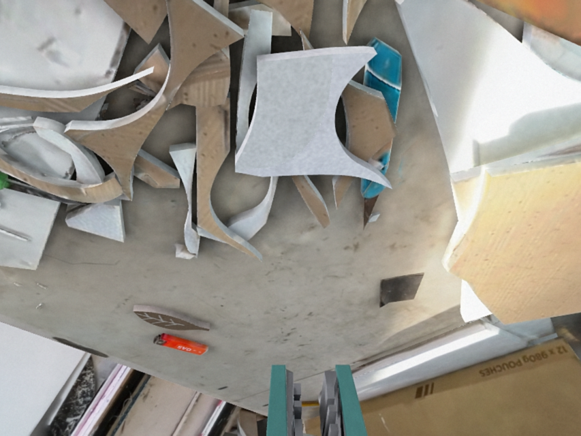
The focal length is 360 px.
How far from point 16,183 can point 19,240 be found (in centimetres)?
8.1

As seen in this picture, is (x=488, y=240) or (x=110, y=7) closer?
(x=110, y=7)

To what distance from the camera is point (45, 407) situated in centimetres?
134.9

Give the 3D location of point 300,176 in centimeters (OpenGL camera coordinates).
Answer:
(0.8, 3.7, -31.5)

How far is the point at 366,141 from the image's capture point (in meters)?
0.294

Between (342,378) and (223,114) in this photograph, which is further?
(223,114)

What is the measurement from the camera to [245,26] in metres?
0.227

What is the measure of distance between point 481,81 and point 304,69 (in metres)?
0.140

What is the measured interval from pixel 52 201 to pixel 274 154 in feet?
0.637

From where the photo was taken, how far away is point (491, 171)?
0.986ft

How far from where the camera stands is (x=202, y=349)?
1.833 feet

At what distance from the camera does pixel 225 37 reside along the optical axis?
210 mm

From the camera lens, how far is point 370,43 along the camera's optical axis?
0.254 m

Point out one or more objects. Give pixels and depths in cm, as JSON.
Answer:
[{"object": "foam scrap", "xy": [190, 18], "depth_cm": 19.9}]

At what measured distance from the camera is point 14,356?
1305 mm

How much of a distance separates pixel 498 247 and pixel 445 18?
0.791 feet

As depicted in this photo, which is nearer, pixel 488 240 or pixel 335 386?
pixel 335 386

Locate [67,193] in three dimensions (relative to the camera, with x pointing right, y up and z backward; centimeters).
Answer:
(-18.1, 2.0, -28.3)
